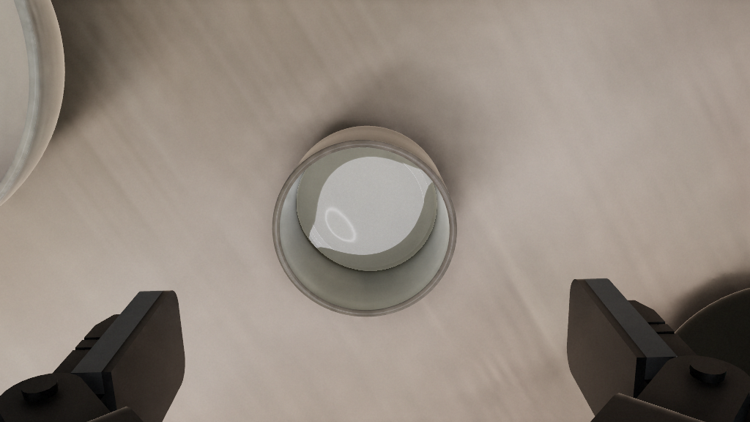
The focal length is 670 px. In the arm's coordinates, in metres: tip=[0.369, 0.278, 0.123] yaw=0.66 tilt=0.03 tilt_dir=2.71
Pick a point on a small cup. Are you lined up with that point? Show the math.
Small cup: at (348, 197)
Spot straight below the gripper: (377, 213)
Gap right in the picture ≈ -0.010 m
Gap up in the picture ≈ 0.007 m
Picture right, in the arm's axes = (cos(yaw), sin(yaw)) = (cos(0.66), sin(0.66)) = (0.790, 0.613)
Picture up, in the arm's axes = (-sin(yaw), cos(yaw)) = (-0.613, 0.790)
Move = gap right · picture right + gap up · picture up = -0.010 · (0.790, 0.613) + 0.007 · (-0.613, 0.790) = (-0.012, -0.001) m
New position = tip + move = (0.369, 0.278) + (-0.012, -0.001) = (0.357, 0.277) m
Distance to move = √((-0.012)² + (-0.001)²) = 0.012 m
Lined up (within 0.02 m)? 0.012 < 0.02, so yes
